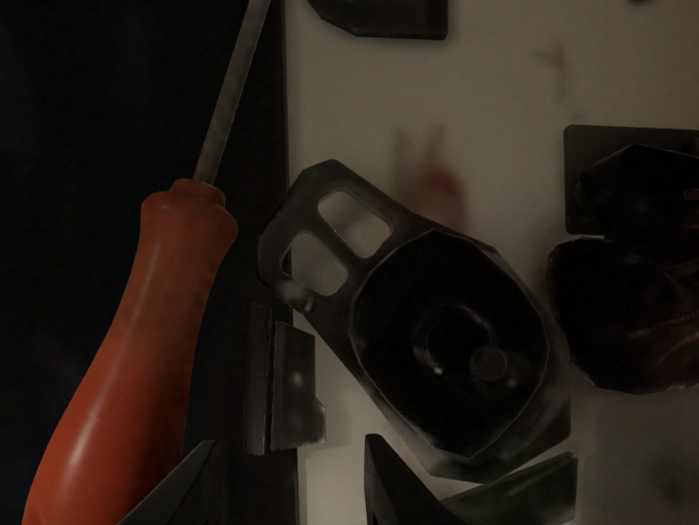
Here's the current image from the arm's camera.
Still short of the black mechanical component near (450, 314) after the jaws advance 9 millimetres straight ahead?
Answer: yes
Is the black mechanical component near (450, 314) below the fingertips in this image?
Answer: no
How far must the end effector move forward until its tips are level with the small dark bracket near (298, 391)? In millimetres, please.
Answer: about 27 millimetres
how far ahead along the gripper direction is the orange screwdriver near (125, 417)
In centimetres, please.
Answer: about 0.7 centimetres
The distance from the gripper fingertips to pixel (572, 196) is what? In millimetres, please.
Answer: about 104 millimetres
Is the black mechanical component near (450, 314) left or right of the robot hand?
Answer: right
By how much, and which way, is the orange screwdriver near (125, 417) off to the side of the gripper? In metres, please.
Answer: 0.035 metres to the left
